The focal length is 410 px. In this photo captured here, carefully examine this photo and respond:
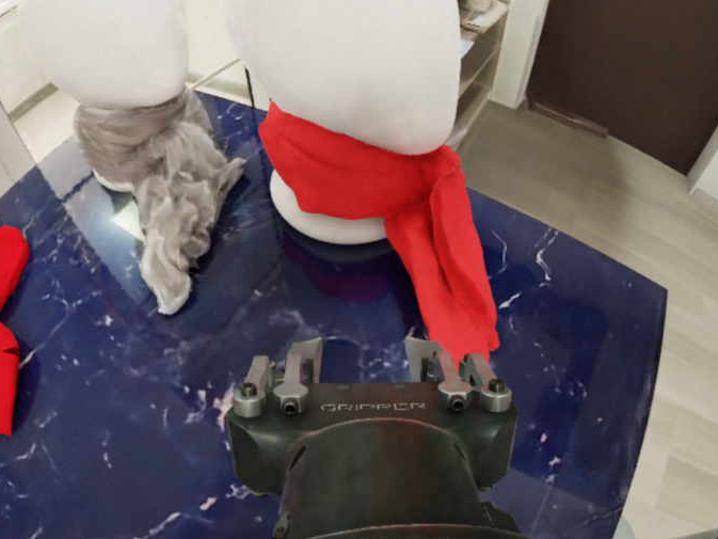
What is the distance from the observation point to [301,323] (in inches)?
12.93

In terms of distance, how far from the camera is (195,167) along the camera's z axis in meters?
0.395

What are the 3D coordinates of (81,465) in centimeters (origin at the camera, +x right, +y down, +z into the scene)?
(-22.2, 15.7, 24.7)

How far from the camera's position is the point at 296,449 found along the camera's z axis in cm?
9.7

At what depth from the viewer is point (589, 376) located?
0.986ft

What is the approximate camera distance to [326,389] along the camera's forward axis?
0.453ft

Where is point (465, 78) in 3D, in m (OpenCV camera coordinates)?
(0.402, -0.716, 1.380)

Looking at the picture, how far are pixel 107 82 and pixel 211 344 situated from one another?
0.862 feet

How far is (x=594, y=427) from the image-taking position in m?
0.275

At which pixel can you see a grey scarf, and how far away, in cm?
[186, 167], 39.6 cm

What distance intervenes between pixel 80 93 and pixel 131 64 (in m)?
0.071

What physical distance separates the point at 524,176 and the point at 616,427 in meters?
1.471

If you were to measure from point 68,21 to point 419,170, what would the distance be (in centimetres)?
34.0

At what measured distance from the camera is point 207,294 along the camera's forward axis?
343mm

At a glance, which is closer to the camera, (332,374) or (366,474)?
(366,474)

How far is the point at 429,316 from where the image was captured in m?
0.293

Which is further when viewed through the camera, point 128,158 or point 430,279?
point 128,158

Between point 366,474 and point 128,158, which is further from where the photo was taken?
point 128,158
